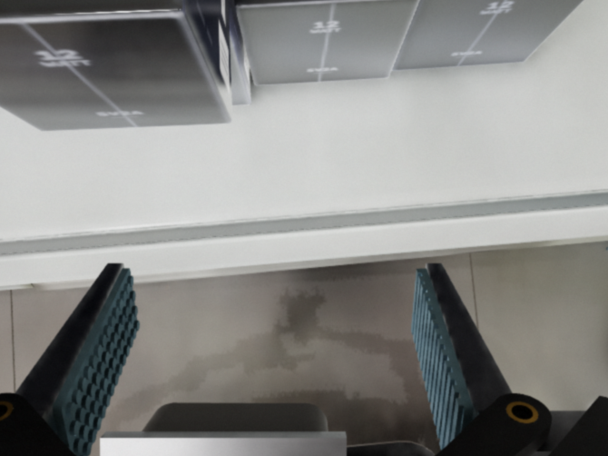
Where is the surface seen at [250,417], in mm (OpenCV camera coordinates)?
(-7, 24, 82)

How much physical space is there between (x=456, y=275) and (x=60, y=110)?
0.978 meters

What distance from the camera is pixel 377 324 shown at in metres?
1.117

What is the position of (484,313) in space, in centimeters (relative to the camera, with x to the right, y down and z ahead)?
(31.1, 14.8, 111.8)

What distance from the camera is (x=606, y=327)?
3.661 feet

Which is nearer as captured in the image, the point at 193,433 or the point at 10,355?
the point at 193,433

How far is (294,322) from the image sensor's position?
43.98 inches

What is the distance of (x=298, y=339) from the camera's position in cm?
111.4

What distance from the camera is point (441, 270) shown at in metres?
0.186

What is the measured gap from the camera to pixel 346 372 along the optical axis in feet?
3.639

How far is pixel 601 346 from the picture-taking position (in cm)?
111.3

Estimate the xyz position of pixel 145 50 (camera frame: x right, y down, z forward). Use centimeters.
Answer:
(-4.1, -4.6, 16.8)

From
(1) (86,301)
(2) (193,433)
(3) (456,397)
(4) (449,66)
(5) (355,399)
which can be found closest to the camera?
(2) (193,433)

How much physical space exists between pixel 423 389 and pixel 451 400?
3.302 ft

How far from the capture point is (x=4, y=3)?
146 mm

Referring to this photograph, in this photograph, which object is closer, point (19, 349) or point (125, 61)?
point (125, 61)

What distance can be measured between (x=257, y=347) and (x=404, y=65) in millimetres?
834

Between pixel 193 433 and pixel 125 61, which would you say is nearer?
pixel 193 433

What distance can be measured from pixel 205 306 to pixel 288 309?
14.3cm

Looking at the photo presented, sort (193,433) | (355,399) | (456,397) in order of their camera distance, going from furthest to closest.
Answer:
(355,399)
(456,397)
(193,433)

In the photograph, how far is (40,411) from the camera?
5.23 inches

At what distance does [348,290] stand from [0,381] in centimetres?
61.5
